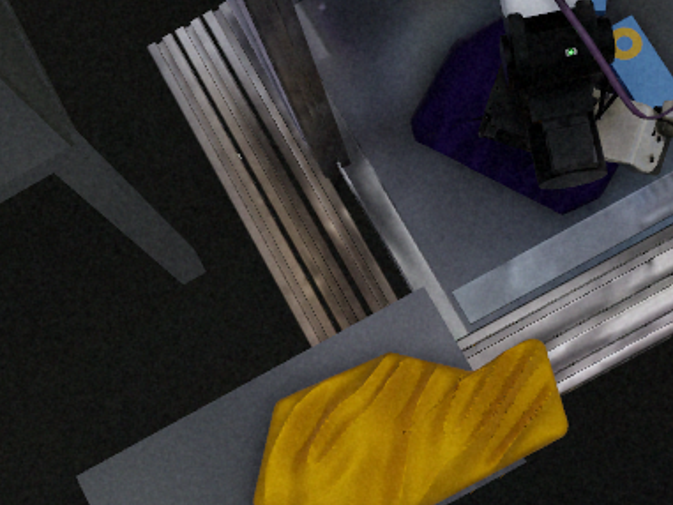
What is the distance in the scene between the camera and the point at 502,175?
1.531 metres

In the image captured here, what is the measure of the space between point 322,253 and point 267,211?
71 millimetres

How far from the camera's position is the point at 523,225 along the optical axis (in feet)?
5.017

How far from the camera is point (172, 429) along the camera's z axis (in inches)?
59.84

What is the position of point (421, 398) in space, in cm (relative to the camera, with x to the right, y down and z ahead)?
(7.6, 13.3, 144.8)

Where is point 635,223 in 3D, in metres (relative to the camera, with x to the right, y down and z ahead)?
(0.280, -0.029, 1.514)

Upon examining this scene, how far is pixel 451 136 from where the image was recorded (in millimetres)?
1545

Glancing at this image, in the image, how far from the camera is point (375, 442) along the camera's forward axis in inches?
57.46

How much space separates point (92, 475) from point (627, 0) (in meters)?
0.707

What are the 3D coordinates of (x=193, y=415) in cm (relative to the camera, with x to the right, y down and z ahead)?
(-14.1, 16.1, 152.1)

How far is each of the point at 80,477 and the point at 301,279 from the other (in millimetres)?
294

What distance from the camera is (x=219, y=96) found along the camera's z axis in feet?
5.207

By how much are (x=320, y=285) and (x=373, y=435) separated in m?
0.166

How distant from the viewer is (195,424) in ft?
4.983

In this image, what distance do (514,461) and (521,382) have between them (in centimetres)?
7.5

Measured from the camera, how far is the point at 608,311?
59.74 inches

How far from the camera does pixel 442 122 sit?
60.95 inches

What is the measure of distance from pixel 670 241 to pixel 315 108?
1.252 ft
